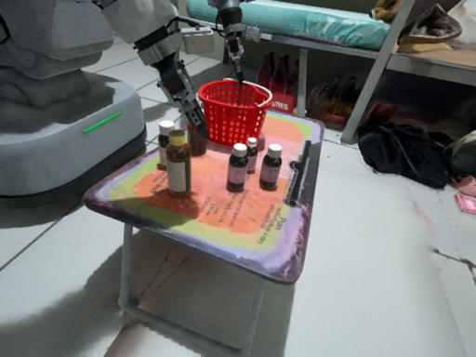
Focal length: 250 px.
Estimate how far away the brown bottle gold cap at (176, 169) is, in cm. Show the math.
Actual span ≈ 4.7 cm
Edge pixels: (166, 169), (191, 169)
Span in pixels = 191 − 166 = 25 px
Distance from the camera = focal length × actual span / span in pixels = 250 × 4.7 / 25 = 47.0 cm
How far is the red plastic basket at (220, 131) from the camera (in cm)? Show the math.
Actual span ≈ 16.2 cm
Edge pixels: (202, 106), (263, 120)
Span in pixels = √((263 − 202)² + (120 − 106)²) = 63 px
Distance from the camera = focal length × actual span / span in pixels = 250 × 16.2 / 63 = 64.3 cm
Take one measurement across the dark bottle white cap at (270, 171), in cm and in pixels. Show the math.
Actual span ≈ 4.0 cm
Edge pixels: (261, 169), (278, 173)
Span in pixels = √((278 − 261)² + (173 − 169)²) = 17 px
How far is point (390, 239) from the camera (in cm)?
85.5
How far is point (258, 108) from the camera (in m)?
0.601
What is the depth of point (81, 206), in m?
0.796
